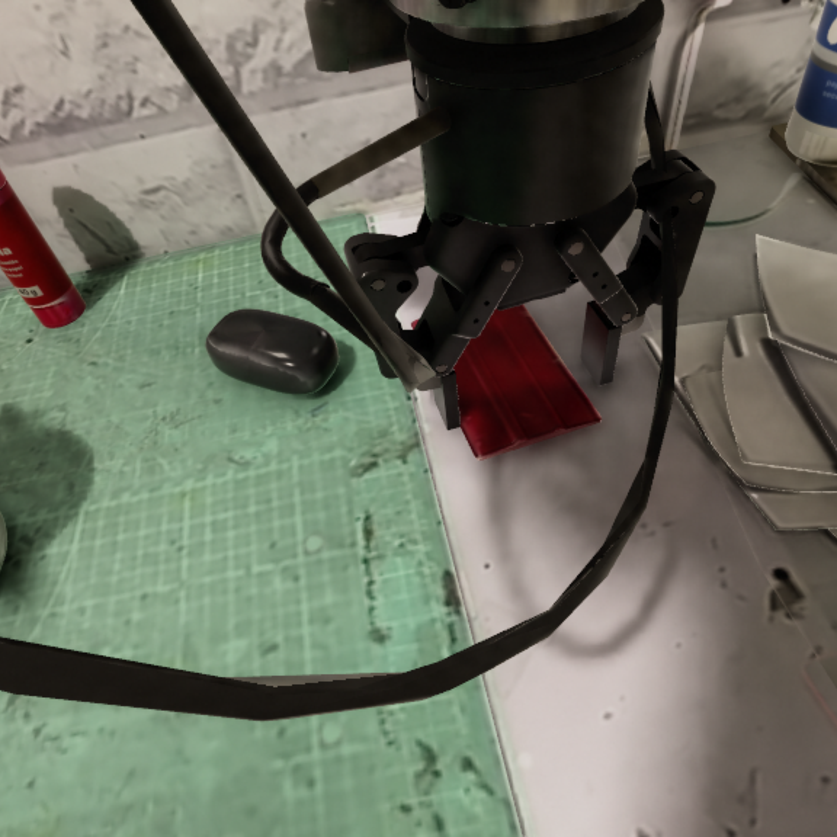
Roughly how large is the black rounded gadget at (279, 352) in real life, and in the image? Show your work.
True span ≈ 7.0 cm
Edges: (208, 335), (337, 367)
Span in the image = sqrt((337 - 208)^2 + (367 - 335)^2) = 133 px
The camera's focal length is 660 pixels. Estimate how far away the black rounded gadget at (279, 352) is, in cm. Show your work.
Depth = focal length * true span / span in the image = 660 * 7.0 / 133 = 34.7 cm
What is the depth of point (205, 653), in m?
0.260
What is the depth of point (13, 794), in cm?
23.6
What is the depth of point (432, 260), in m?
0.247
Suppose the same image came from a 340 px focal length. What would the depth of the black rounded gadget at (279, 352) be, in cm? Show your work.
Depth = focal length * true span / span in the image = 340 * 7.0 / 133 = 17.9 cm
